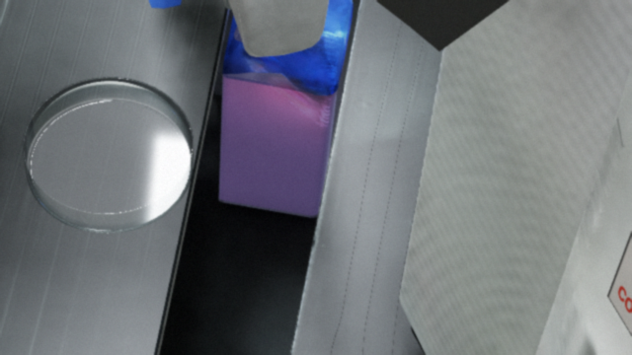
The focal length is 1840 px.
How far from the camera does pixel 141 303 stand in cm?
93.7

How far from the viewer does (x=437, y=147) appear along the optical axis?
2.558 ft

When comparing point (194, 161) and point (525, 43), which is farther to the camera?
point (194, 161)

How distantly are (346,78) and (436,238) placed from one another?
0.23 m

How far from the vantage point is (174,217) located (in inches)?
38.13

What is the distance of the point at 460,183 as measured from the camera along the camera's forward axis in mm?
766

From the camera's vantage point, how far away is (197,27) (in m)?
1.04

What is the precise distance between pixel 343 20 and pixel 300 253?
0.16 meters

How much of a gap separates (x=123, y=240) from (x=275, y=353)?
0.586 ft

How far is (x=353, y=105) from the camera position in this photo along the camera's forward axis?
1.02 metres

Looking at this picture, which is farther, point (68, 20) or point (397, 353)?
point (68, 20)

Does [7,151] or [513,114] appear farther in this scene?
[7,151]

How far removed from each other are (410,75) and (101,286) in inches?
8.67

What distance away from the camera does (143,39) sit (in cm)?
103.6

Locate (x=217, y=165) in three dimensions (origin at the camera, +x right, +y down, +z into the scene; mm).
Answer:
(-63, -8, 1180)

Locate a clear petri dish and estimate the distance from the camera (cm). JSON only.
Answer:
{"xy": [114, 174], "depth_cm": 98.0}

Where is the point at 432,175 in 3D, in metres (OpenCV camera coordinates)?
(0.050, -0.001, 0.798)

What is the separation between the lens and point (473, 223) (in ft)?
2.51
